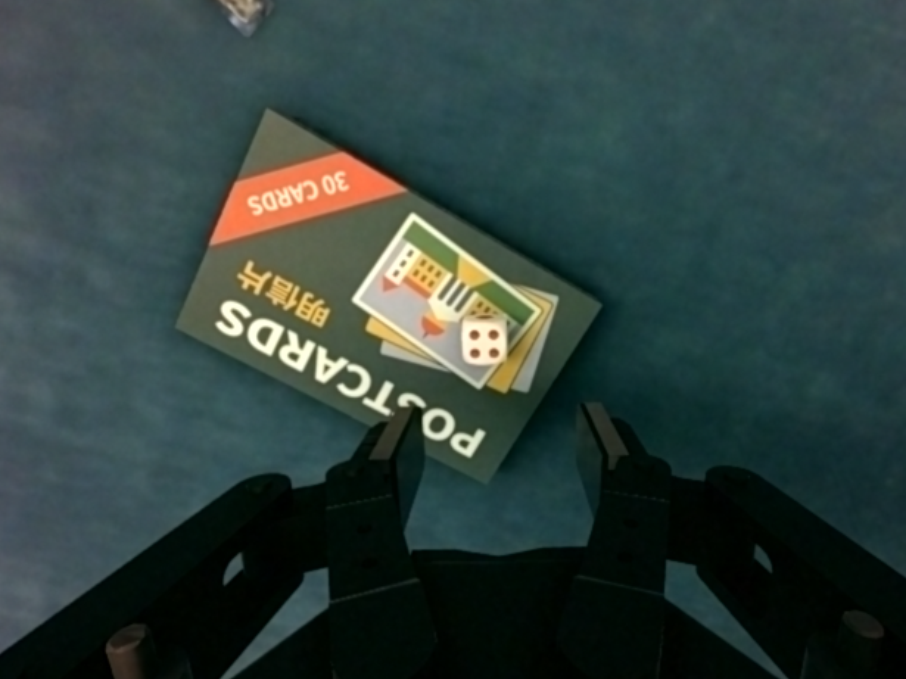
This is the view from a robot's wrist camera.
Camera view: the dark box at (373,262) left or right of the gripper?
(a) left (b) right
a
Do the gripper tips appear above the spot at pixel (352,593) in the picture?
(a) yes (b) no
a
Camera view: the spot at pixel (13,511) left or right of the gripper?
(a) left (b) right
a
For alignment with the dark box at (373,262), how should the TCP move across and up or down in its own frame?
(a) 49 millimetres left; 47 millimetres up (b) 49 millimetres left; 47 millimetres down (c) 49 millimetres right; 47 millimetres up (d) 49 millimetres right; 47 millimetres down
a
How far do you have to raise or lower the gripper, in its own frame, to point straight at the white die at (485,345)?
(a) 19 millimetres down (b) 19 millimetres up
b
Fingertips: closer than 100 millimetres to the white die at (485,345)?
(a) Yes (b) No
a
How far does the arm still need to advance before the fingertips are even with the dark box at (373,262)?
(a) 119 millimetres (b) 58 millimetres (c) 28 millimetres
b
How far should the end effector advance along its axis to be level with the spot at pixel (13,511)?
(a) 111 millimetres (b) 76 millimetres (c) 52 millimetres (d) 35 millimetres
b
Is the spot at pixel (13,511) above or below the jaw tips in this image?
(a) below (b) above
a
